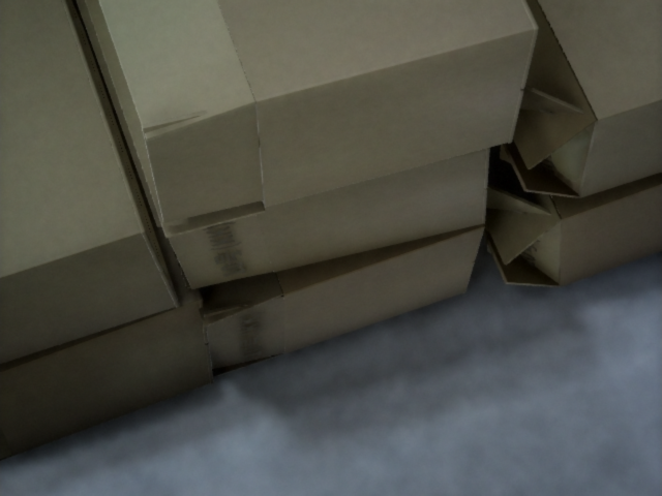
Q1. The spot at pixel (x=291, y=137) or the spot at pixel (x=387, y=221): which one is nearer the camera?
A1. the spot at pixel (x=291, y=137)

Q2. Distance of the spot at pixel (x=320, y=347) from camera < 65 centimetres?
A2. no

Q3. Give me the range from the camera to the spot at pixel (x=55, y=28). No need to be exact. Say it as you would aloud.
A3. seventy-four centimetres

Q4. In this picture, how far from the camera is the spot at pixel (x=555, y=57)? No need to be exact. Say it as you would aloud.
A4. seventy-three centimetres

